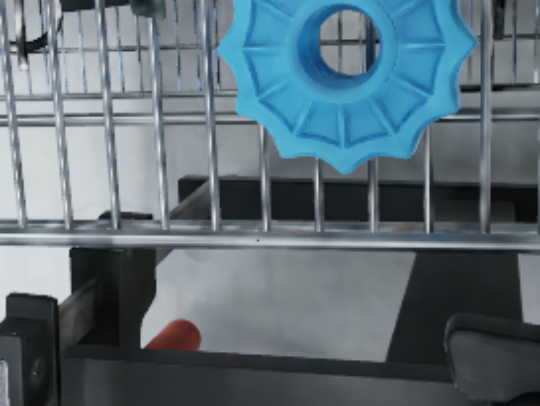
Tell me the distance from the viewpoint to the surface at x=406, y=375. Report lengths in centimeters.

33.2 centimeters.

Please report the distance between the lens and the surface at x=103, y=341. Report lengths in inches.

15.3 inches.

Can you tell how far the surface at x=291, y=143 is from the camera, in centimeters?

32.5 centimeters.

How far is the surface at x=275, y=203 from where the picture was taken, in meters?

1.020 meters.

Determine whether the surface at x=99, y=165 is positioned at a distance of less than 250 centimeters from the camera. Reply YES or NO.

YES.

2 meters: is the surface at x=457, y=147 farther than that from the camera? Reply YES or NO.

NO.

